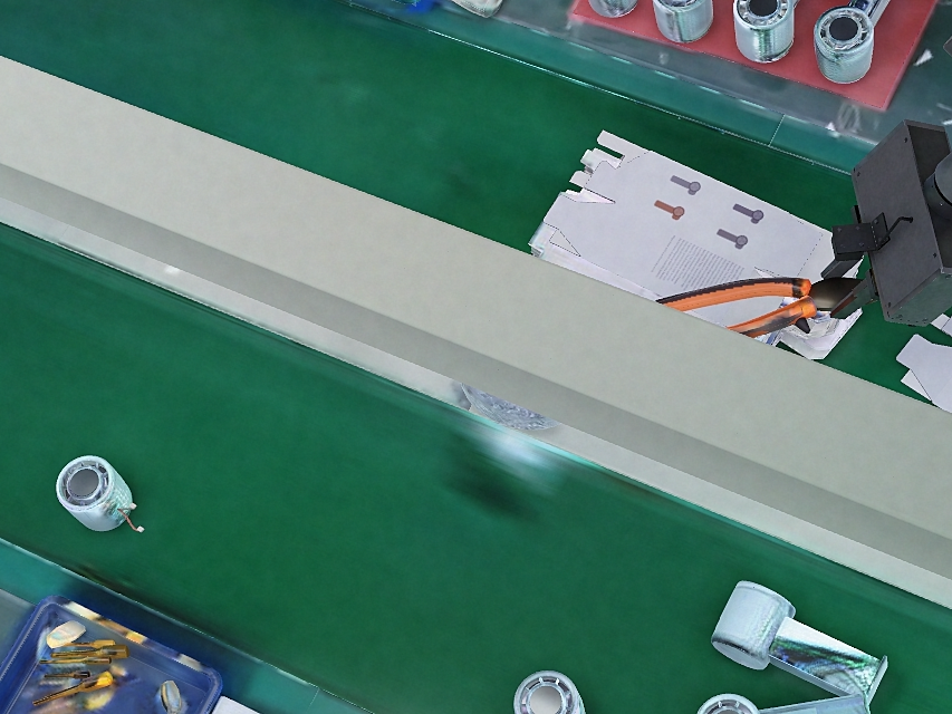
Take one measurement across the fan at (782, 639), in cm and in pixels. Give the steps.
True size ≈ 15.0 cm
Opposite edges: (723, 610), (877, 687)
Size in pixels = sqrt((877 - 723)^2 + (687 - 610)^2) = 172 px
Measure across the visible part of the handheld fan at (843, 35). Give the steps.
True size ≈ 6.2 cm
Opposite edges: (814, 26), (873, 44)
Size in pixels = sqrt((873 - 814)^2 + (44 - 26)^2) = 62 px
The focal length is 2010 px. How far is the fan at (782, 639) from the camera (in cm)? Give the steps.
Depth = focal length * true size / size in pixels = 2010 * 15.0 / 172 = 175.3 cm
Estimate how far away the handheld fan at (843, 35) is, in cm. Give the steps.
Depth = focal length * true size / size in pixels = 2010 * 6.2 / 62 = 201.0 cm
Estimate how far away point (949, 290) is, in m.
1.651
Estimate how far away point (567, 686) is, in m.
1.773
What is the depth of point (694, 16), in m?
2.065
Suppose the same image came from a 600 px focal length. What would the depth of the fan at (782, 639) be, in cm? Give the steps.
Depth = focal length * true size / size in pixels = 600 * 15.0 / 172 = 52.3 cm
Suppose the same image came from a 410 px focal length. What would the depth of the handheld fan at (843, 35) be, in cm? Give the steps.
Depth = focal length * true size / size in pixels = 410 * 6.2 / 62 = 41.0 cm
